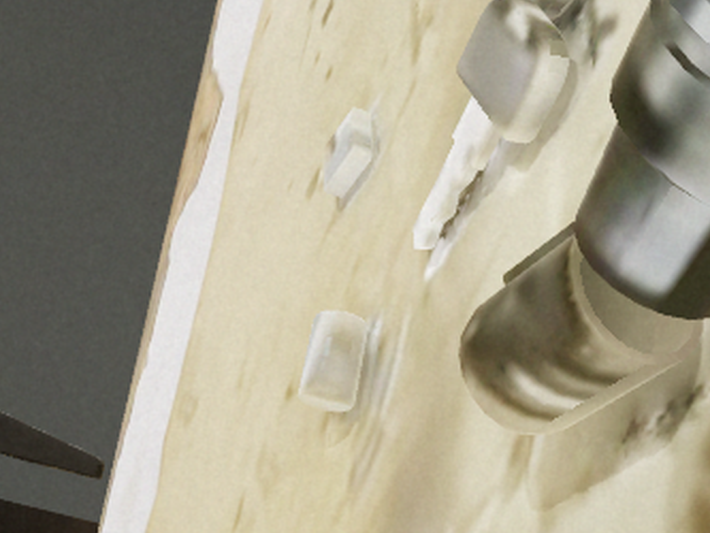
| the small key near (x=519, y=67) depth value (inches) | 8 |
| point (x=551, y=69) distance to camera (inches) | 8 |
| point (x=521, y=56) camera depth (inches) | 8 |
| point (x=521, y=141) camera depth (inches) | 8 |
